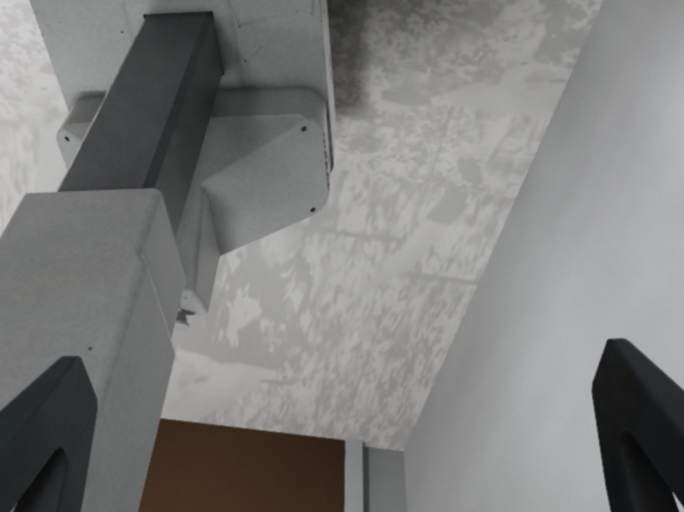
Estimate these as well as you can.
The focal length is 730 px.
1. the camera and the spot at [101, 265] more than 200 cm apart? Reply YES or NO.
NO
